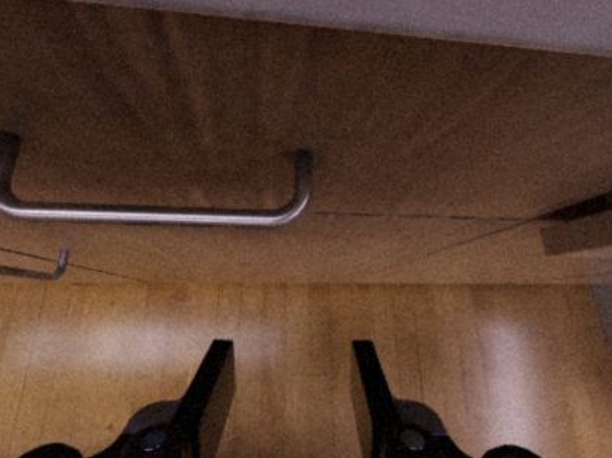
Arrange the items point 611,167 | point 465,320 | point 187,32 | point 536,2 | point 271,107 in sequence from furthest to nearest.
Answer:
point 465,320
point 611,167
point 271,107
point 187,32
point 536,2

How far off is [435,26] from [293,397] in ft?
2.805

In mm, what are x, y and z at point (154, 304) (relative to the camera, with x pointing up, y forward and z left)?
(-184, 781, 376)

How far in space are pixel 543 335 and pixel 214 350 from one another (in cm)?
108.1

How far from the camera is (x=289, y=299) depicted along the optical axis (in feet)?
2.705

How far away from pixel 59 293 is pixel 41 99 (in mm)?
871

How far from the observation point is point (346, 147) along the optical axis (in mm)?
115

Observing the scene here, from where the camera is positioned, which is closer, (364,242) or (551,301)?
(364,242)

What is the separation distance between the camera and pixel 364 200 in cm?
17.3

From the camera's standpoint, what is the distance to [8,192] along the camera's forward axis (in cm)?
10.0

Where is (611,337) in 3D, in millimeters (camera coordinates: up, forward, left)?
(-310, 912, -882)

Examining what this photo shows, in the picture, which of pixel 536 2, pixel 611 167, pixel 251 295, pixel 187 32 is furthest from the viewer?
pixel 251 295

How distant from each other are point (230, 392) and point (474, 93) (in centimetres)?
12.1

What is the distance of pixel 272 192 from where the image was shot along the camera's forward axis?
0.527 feet

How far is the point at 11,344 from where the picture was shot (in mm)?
723

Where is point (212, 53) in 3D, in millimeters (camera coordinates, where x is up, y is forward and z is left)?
(41, 71, 22)

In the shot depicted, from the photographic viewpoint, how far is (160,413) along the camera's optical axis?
8.2cm

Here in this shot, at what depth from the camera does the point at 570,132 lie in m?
0.106

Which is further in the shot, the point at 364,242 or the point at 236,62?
the point at 364,242

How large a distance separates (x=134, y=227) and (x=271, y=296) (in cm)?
62.1

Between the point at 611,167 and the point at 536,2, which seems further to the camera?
the point at 611,167

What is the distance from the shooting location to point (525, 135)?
0.352 ft

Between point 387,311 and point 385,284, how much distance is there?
71 mm
